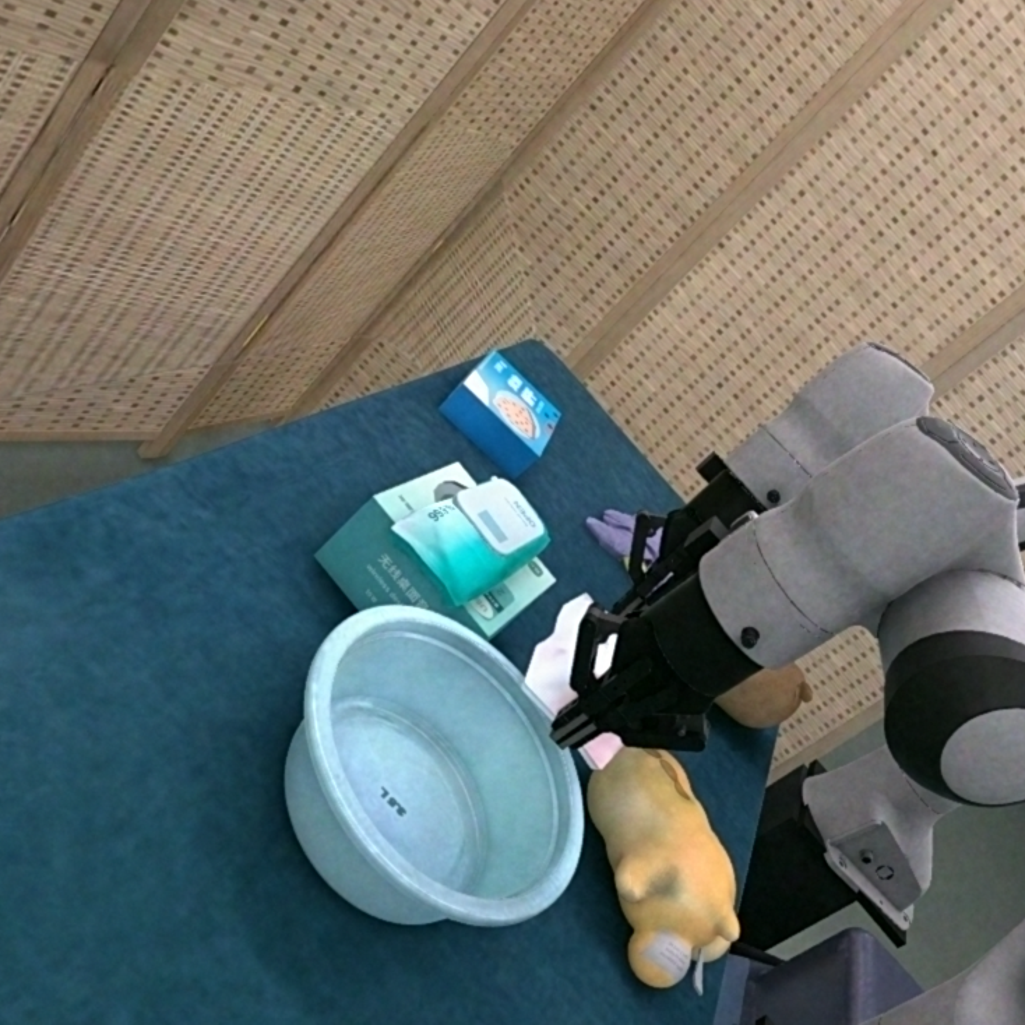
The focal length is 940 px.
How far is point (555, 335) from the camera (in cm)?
202.9
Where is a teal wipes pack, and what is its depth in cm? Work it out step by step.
Location: (444, 548)
Edge pixels: (444, 501), (506, 579)
Size in pixels = sqrt((506 - 444)^2 + (579 - 501)^2) = 100 px
Physical size ≈ 9.2 cm
Depth = focal length * physical size / size in pixels = 940 * 9.2 / 100 = 86.5 cm
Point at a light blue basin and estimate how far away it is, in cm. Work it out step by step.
Location: (383, 765)
Edge pixels: (430, 922), (439, 614)
Size in pixels = sqrt((439 - 430)^2 + (922 - 614)^2) = 308 px
Physical size ≈ 23.7 cm
Depth = focal length * physical size / size in pixels = 940 * 23.7 / 308 = 72.3 cm
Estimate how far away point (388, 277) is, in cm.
192.5
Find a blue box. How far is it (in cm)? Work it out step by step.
Location: (499, 402)
Edge pixels: (465, 378), (542, 451)
Size in pixels = sqrt((542 - 465)^2 + (451 - 378)^2) = 106 px
Physical size ≈ 13.9 cm
Depth = focal length * physical size / size in pixels = 940 * 13.9 / 106 = 123.3 cm
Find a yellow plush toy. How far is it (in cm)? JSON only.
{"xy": [687, 923], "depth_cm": 81.8}
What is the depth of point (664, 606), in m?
0.61
